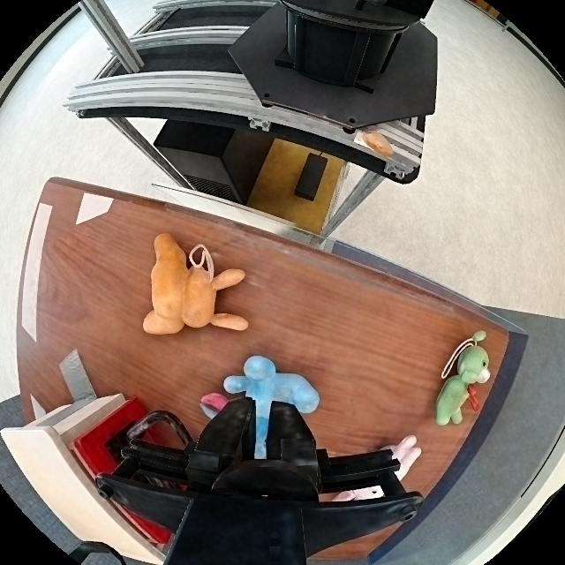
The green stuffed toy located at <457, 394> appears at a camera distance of 0.15 m.
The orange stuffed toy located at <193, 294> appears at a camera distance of 0.15 m.
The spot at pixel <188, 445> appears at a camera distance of 0.07 m.
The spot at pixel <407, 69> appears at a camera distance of 0.14 m.
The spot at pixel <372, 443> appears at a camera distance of 0.17 m.
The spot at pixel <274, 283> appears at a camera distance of 0.17 m.
